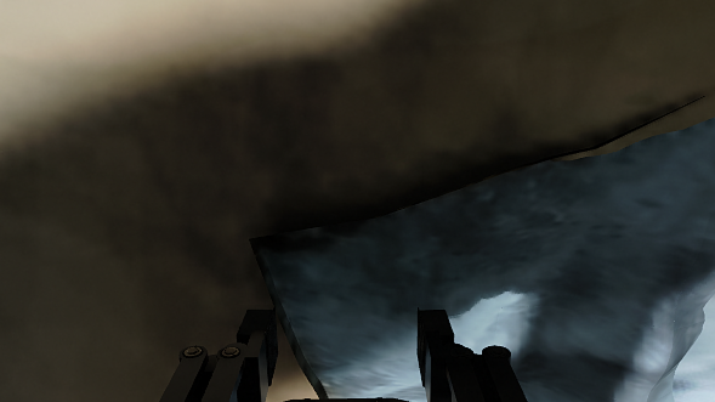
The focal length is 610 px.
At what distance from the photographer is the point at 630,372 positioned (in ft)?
0.708

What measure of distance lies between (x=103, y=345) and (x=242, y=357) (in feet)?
0.308

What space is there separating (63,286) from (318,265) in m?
0.091

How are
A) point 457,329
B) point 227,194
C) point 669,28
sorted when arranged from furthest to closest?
point 457,329 → point 227,194 → point 669,28

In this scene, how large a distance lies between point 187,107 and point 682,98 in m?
0.136

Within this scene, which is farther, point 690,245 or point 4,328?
point 4,328

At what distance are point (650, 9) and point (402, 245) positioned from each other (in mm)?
94

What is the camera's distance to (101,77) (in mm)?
163

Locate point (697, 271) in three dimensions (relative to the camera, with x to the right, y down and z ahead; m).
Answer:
(0.109, 0.023, 0.197)

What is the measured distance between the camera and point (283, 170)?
18.1cm

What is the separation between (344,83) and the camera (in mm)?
164

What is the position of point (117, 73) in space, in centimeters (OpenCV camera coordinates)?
(-6.4, -3.4, 16.2)

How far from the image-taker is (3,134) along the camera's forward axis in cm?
17.3

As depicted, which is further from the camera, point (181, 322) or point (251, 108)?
point (181, 322)

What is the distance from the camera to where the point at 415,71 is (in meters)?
0.162

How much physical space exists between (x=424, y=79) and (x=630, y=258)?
94 millimetres

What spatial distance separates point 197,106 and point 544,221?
4.30 inches

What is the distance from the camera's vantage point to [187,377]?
154mm

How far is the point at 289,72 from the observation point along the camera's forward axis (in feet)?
0.532

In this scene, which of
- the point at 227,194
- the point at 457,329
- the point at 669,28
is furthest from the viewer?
the point at 457,329

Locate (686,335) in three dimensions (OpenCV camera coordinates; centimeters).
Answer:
(11.2, 4.6, 20.8)

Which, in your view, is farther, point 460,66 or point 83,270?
point 83,270

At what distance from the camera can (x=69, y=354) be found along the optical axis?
0.763 ft
